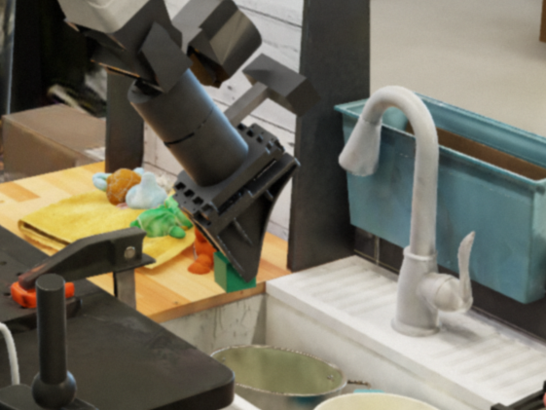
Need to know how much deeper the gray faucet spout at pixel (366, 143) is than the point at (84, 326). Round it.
approximately 0.4 m
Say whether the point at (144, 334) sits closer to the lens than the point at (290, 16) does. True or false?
true
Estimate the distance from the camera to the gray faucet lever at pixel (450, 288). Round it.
approximately 1.4 m
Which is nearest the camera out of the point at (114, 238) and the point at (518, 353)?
the point at (114, 238)
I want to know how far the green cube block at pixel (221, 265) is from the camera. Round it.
approximately 1.4 m
